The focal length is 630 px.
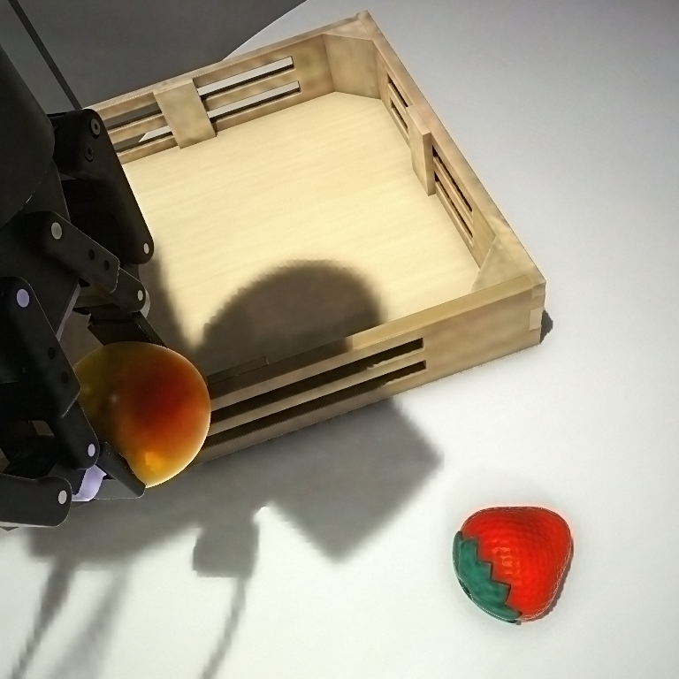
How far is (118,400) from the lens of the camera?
220 mm

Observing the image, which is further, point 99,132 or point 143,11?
point 143,11

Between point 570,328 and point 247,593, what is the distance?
0.213m

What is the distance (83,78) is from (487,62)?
0.801 meters

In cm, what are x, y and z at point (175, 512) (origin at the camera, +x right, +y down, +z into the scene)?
(-8.4, 8.9, 32.0)

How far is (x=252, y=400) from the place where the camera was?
30.9cm

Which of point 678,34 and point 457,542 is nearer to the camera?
point 457,542

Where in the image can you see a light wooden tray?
(298, 287)

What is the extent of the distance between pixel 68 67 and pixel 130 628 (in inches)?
38.81

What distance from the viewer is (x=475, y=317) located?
298 millimetres

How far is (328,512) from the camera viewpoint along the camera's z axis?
305 millimetres

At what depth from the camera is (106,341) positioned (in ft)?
0.818

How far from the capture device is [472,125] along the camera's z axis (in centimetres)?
44.5

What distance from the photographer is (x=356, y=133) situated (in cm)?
45.6

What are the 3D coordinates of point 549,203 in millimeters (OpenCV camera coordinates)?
(131, -85, 390)

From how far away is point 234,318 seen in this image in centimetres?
37.9

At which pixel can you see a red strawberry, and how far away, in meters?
[522,566], 0.235 meters

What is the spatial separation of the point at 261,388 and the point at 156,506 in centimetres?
9.1

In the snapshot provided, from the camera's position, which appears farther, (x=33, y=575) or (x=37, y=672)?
(x=33, y=575)
